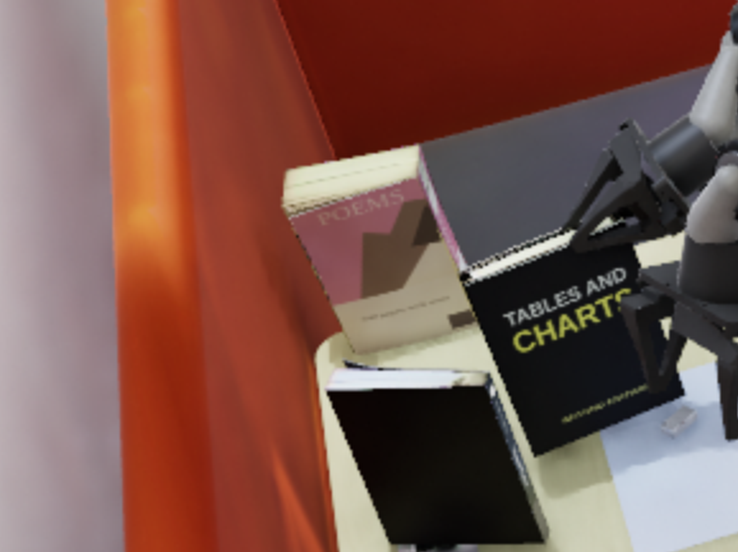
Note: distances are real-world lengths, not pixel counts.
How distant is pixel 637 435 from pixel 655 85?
956mm

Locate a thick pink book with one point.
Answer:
(376, 231)

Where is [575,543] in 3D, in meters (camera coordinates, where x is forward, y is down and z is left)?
(2.350, 0.230, -0.178)

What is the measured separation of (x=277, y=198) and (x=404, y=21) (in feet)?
1.842

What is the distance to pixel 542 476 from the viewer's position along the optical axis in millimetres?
2425

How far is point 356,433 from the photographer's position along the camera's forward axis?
2.319 m

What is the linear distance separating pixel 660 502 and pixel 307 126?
98.7cm

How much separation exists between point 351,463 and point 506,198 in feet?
2.539

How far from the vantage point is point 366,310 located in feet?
8.468

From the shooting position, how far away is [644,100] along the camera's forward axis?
3283mm

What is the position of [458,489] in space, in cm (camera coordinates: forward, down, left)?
(233.5, 18.2, -7.6)

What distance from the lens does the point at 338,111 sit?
3.343 meters

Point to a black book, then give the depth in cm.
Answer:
(458, 481), 232.8 cm

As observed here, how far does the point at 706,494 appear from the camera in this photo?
2.345 metres

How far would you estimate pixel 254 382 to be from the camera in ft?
7.544

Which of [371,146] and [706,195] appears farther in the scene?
[371,146]

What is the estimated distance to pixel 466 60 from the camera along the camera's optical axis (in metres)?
3.306
